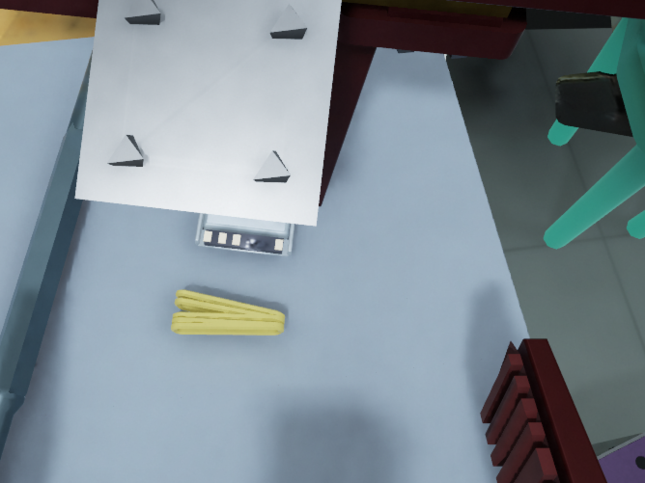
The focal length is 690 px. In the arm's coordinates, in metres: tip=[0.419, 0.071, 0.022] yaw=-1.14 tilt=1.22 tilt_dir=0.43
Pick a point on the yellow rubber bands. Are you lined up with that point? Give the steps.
Yellow rubber bands: pixel (244, 315)
Spot straight below the gripper: (234, 409)
Error right in the image ≈ 0.002 m
Error up in the image ≈ 0.020 m
Image right, in the arm's axes = (cos(yaw), sin(yaw)) = (cos(-1.14), sin(-1.14)) = (0.418, -0.909)
Image up, in the arm's axes = (-sin(yaw), cos(yaw)) = (0.909, 0.418)
Move = error right * image right + error up * image up = 0.002 * (0.418, -0.909) + 0.020 * (0.909, 0.418) = (0.019, 0.007) m
Target = tip + move = (0.419, 0.071) + (0.019, 0.007) = (0.438, 0.078) m
Length of the move = sqrt(0.019^2 + 0.007^2) = 0.02025 m
Lined up (within 0.02 m)? 0.02025 >= 0.02, so no
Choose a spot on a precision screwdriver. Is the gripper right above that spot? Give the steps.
Precision screwdriver: pixel (31, 299)
Spot straight below the gripper: (234, 409)
Error right in the image ≈ -0.046 m
Error up in the image ≈ 0.024 m
Image right, in the arm's axes = (cos(yaw), sin(yaw)) = (cos(-1.14), sin(-1.14)) = (0.418, -0.909)
Image up, in the arm's axes = (-sin(yaw), cos(yaw)) = (0.909, 0.418)
Move = error right * image right + error up * image up = -0.046 * (0.418, -0.909) + 0.024 * (0.909, 0.418) = (0.003, 0.052) m
Target = tip + move = (0.419, 0.071) + (0.003, 0.052) = (0.422, 0.123) m
Length of the move = sqrt(0.003^2 + 0.052^2) = 0.052 m
Lined up (within 0.02 m)? 0.052 >= 0.02, so no
